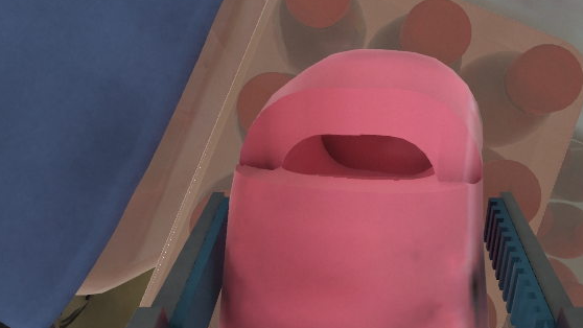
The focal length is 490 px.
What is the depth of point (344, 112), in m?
0.137
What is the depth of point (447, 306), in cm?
11.9
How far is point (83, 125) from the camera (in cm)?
21.2
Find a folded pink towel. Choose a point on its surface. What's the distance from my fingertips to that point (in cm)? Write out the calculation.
Where the fingertips would meet: at (362, 215), depth: about 15.5 cm
Folded pink towel: at (355, 164), depth: about 19.2 cm
Ahead = object depth - fingertip depth = 19.2 - 15.5 = 3.7 cm
Right of the fingertips: about -0.2 cm
Down from the fingertips: about -1.3 cm
Distance = sqrt(ahead^2 + right^2 + down^2) = sqrt(3.7^2 + (-0.2)^2 + (-1.3)^2) = 3.9 cm
